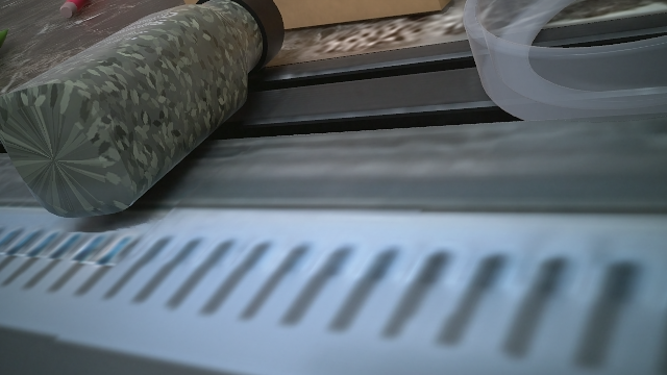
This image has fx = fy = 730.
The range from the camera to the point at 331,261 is 5.8 in.
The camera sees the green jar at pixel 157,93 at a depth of 7.7 in.
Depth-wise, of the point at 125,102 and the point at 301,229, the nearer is the point at 301,229.
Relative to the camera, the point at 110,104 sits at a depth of 7.1 in.
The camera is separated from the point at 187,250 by 6.8 in.
